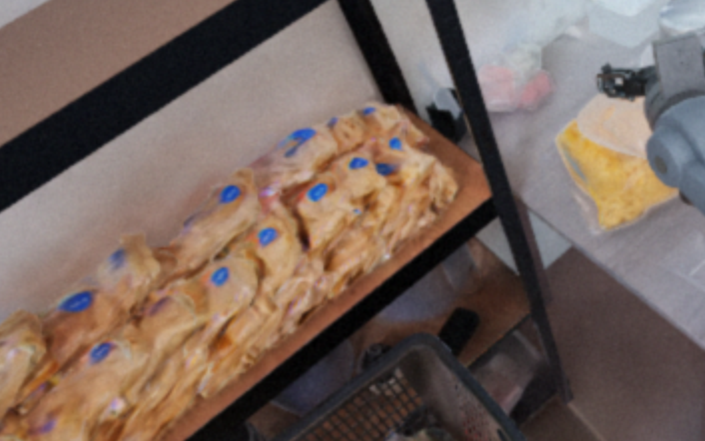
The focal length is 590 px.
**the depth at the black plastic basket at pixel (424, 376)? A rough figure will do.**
Roughly 90 centimetres.

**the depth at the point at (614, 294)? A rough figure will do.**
Roughly 158 centimetres.

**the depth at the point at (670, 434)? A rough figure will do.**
Roughly 134 centimetres.

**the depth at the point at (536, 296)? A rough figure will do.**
Roughly 111 centimetres.

